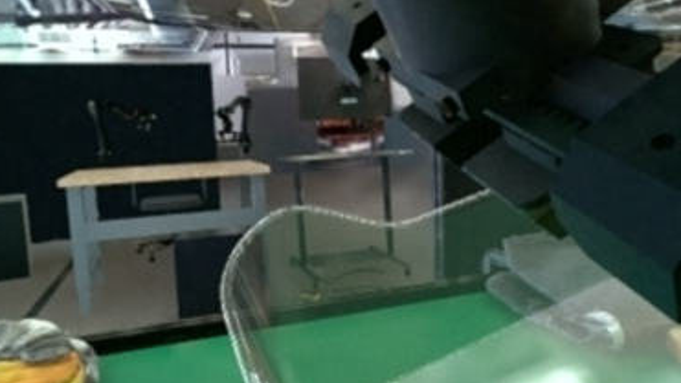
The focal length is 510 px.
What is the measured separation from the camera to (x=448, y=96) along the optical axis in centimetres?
13.5

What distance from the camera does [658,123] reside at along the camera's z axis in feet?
0.328

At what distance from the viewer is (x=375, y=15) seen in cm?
19.4

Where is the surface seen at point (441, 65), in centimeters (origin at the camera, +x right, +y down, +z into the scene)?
(2.7, -3.4, 13.5)

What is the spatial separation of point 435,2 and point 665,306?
81 millimetres

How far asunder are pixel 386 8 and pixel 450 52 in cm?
2.1

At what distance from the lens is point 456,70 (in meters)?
0.134

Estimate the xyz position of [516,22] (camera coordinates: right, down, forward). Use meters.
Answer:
(0.042, -0.040, 0.122)

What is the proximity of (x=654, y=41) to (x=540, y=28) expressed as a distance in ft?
0.114

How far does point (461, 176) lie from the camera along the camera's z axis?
1.867 meters

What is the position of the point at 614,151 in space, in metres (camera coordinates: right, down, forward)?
(0.053, -0.008, 0.100)

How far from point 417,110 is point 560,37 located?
0.073 metres

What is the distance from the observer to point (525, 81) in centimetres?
13.3

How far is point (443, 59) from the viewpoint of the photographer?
5.25 inches

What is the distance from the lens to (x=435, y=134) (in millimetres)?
181

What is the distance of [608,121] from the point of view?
106mm

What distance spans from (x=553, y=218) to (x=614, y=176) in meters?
0.095
